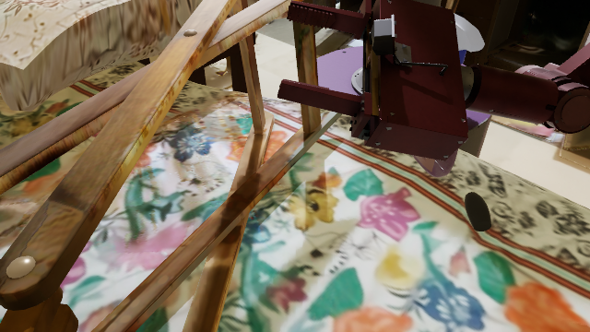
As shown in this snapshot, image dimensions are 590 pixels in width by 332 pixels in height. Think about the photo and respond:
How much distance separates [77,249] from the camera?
0.283 metres

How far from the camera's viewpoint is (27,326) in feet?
0.815

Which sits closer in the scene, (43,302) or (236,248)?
(43,302)

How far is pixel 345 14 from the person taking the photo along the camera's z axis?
1.556ft

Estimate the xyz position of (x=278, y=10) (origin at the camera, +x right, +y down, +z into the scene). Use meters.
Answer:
(-0.021, -0.202, 0.614)

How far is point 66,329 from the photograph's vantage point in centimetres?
28.4

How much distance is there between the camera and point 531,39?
207.4 centimetres

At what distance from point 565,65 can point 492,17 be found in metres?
1.559

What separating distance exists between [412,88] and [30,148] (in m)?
0.333

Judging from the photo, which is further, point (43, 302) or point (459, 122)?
point (459, 122)

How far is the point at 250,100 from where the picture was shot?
806 mm

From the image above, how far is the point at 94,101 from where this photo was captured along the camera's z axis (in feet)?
1.452

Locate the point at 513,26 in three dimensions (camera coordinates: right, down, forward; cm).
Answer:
(97.4, -62.1, 209.8)

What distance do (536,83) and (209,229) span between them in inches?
16.93

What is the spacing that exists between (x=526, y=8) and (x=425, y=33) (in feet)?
6.121

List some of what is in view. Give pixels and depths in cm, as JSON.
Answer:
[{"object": "brown wooden folding stand", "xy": [88, 191], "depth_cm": 31.0}, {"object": "small black block", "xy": [482, 211], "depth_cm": 67.8}]

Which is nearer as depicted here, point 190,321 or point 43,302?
point 43,302

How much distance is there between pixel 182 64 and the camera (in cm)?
45.6
